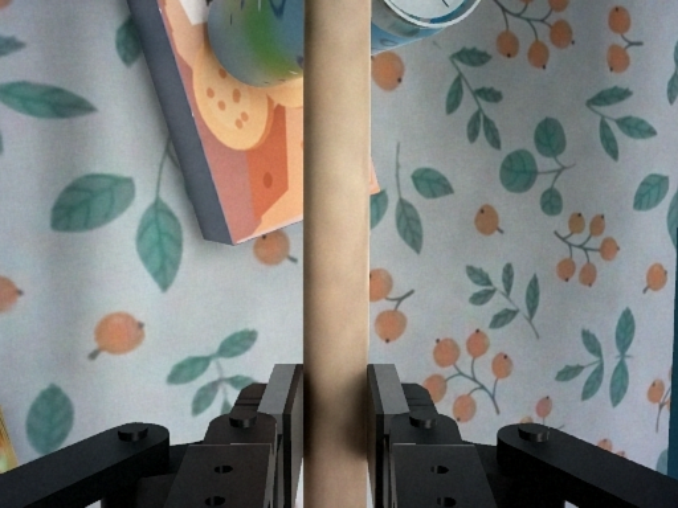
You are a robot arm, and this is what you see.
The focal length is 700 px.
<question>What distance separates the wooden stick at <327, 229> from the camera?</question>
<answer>Approximately 15.7 cm.</answer>
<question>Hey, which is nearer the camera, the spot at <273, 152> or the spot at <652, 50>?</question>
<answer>The spot at <273, 152>.</answer>
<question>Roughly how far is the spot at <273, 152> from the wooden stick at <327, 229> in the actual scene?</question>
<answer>Approximately 20.7 cm.</answer>
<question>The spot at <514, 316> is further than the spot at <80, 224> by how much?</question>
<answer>Approximately 14.9 cm.</answer>
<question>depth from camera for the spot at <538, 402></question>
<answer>Approximately 53.0 cm.</answer>
